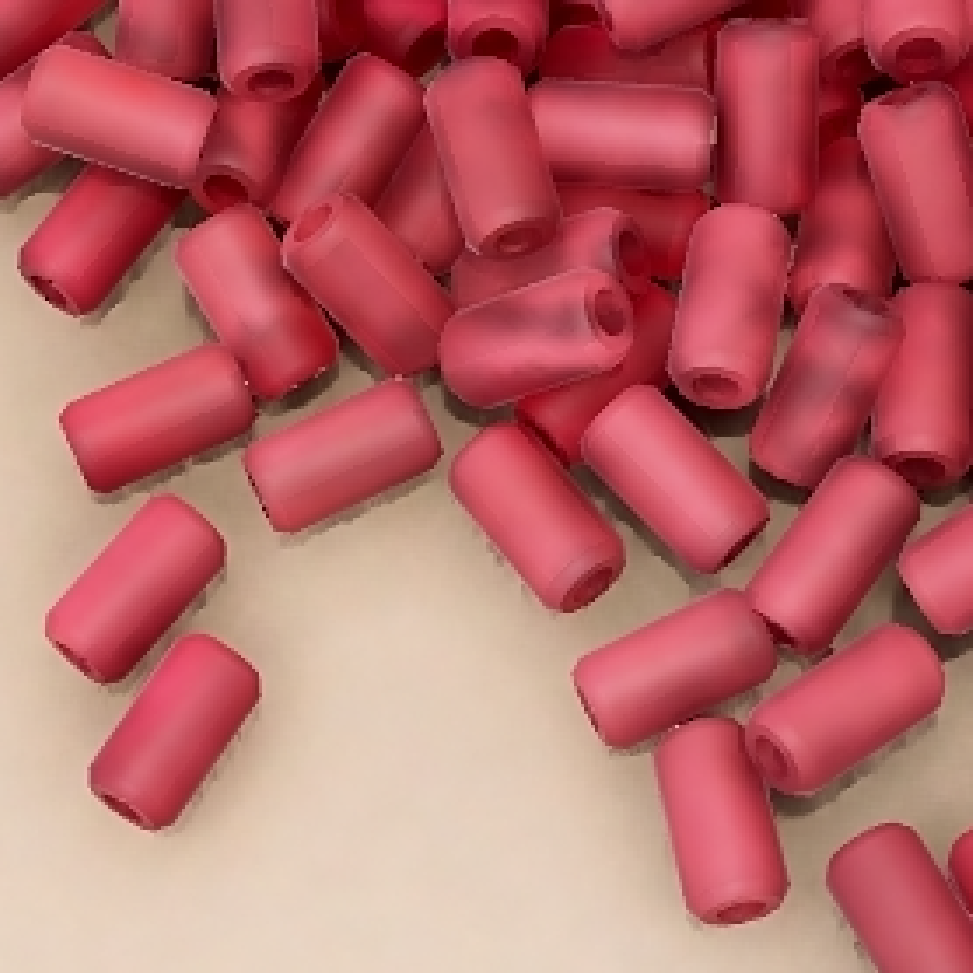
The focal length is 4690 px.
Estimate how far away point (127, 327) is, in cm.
27.0
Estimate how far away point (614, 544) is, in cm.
25.7
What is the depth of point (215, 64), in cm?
27.0
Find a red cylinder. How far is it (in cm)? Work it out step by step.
Location: (365, 439)
Edge pixels: (255, 496), (429, 415)
Span in pixels = √((429 − 255)² + (496 − 415)²) = 192 px
Real span ≈ 1.1 cm
Depth = focal length × real span / span in pixels = 4690 × 1.1 / 192 = 26.9 cm
